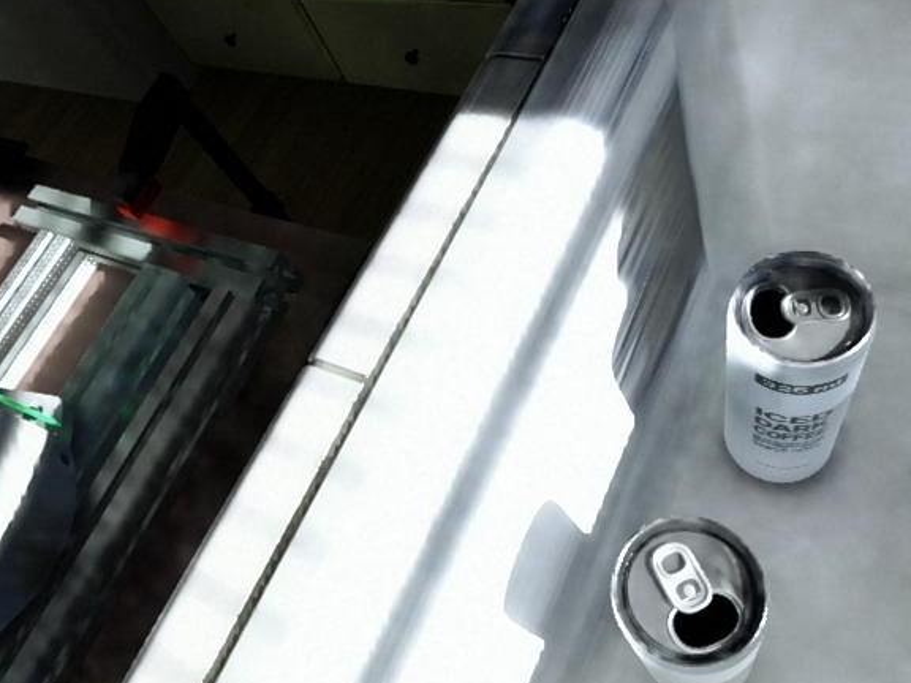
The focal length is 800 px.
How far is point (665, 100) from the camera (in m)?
0.359
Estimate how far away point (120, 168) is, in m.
0.598
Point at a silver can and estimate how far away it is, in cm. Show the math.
Pixel: (699, 637)
Edges: (632, 646), (759, 562)
Size in pixels = sqrt((759 - 632)^2 + (646 - 562)^2) = 152 px
Actual size ≈ 5.5 cm
Depth = focal length * actual size / size in pixels = 800 * 5.5 / 152 = 28.9 cm
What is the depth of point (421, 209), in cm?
31.3
